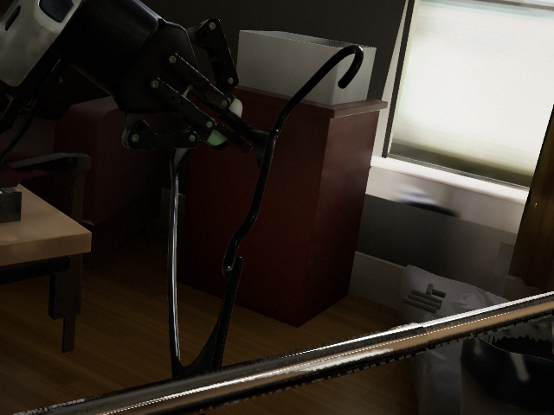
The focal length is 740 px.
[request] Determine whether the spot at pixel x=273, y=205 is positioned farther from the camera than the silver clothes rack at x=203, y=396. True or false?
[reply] true
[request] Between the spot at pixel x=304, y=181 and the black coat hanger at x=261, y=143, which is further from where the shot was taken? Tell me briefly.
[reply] Farther: the spot at pixel x=304, y=181
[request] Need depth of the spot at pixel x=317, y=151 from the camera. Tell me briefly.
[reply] I'd say 7.2 feet.
